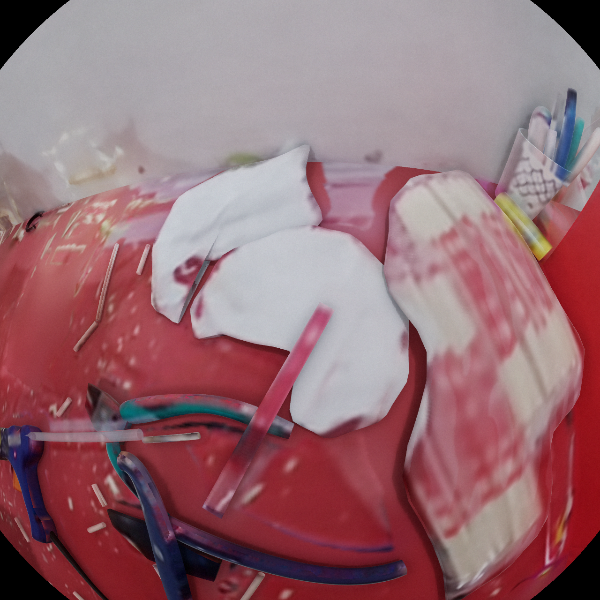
Prompt: Please identify which of the crumpled white tissue seen at x=194, y=237 and the thin pale rod seen at x=192, y=436 is nearest the camera.
Response: thin pale rod

Prompt: The dark blue pliers seen at x=161, y=538 or the teal-handled cutters seen at x=126, y=412: which one is nearer the camera?
Response: dark blue pliers

Prompt: ok so pixel x=161, y=230 and the translucent pinkish strip seen at x=285, y=380, which one is further away from the camera in this shot
Response: pixel x=161, y=230

Prompt: How far is it from the teal-handled cutters seen at x=126, y=412 over to pixel x=494, y=323? Use m. Leave out the unit.
Response: 0.242

